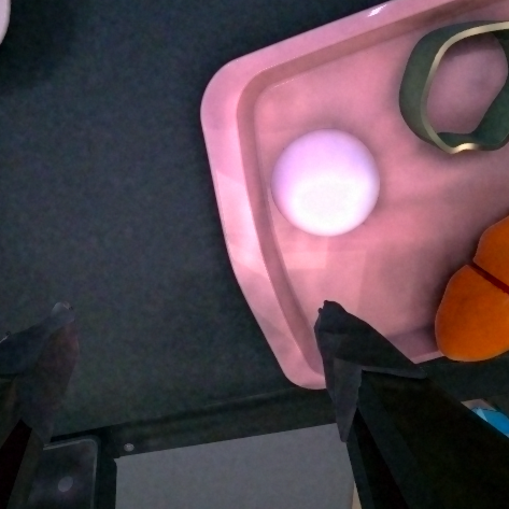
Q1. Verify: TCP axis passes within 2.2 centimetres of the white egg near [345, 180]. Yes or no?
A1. No.

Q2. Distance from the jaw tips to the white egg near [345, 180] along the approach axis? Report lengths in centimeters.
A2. Approx. 5.4 centimetres.

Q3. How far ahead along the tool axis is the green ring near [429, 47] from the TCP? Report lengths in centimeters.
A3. Looks like 8.2 centimetres.

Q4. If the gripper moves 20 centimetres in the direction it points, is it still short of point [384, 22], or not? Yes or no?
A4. No.

